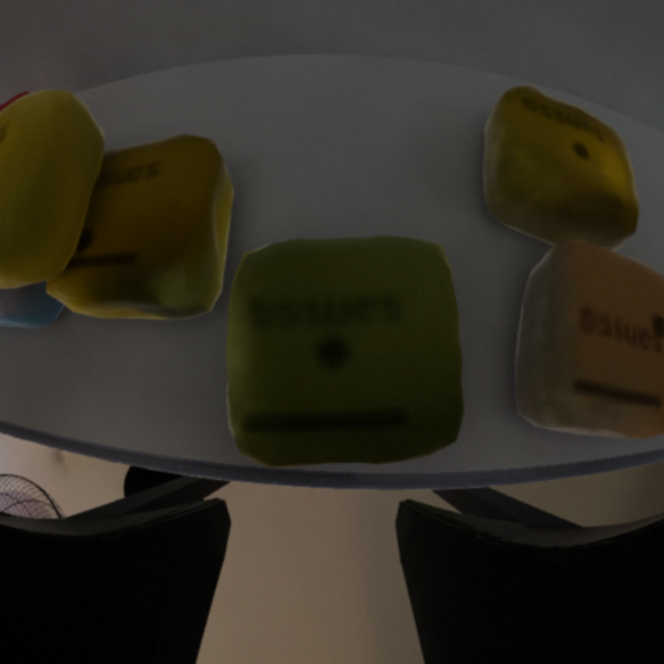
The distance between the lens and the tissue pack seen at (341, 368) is 6 inches.
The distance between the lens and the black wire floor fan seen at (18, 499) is 17 inches.
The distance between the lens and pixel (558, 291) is 6 inches.
